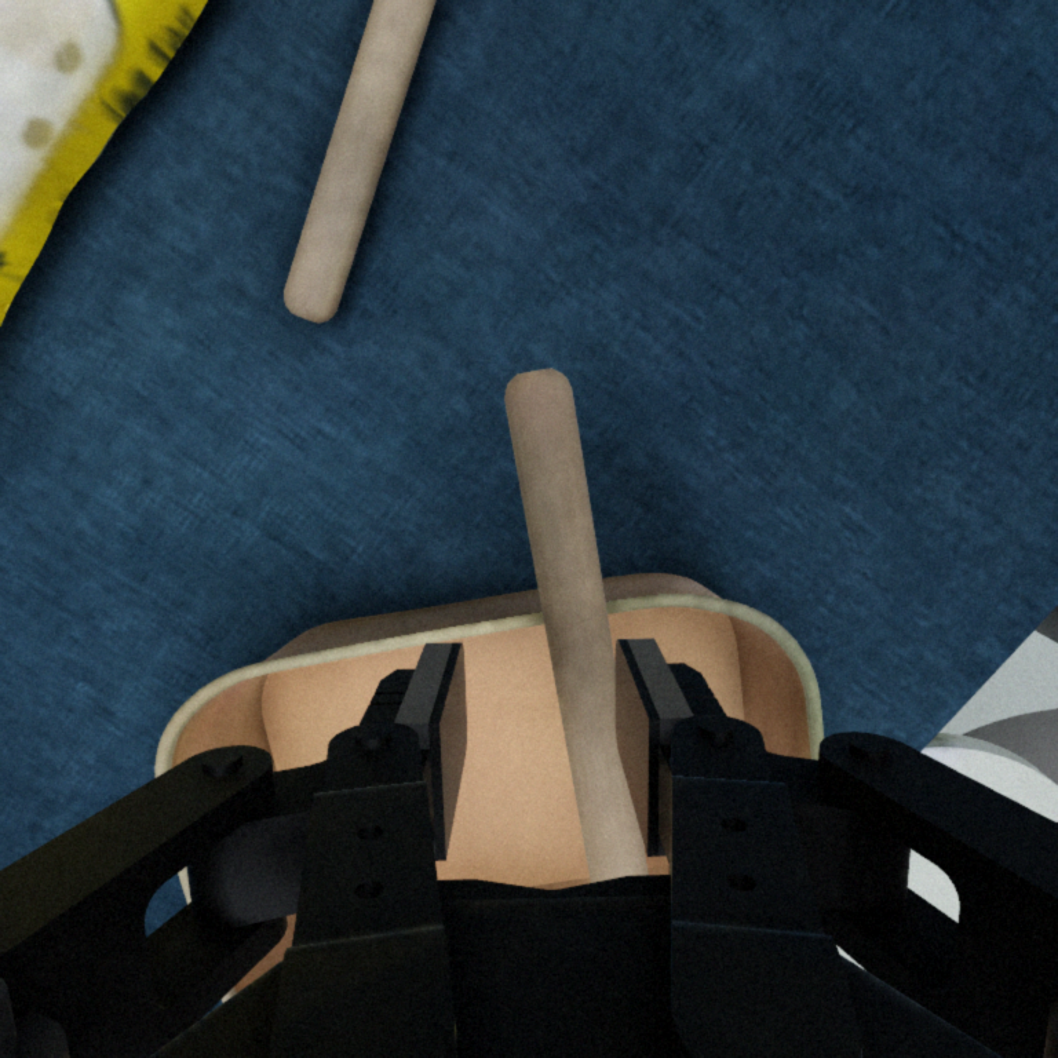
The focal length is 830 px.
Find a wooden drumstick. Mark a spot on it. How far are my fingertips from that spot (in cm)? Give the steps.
Where the fingertips would meet: at (541, 703), depth ≈ 15.1 cm
Wooden drumstick: at (394, 51), depth ≈ 21.2 cm
Forward = object depth - fingertip depth = 21.2 - 15.1 = 6.1 cm
Right of the fingertips ≈ -3.7 cm
Down from the fingertips ≈ -15.4 cm
Total distance = sqrt(forward^2 + right^2 + down^2) = sqrt(6.1^2 + (-3.7)^2 + (-15.4)^2) = 17.0 cm
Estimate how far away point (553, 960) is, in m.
0.072
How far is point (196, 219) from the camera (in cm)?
23.5
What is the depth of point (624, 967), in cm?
7.1
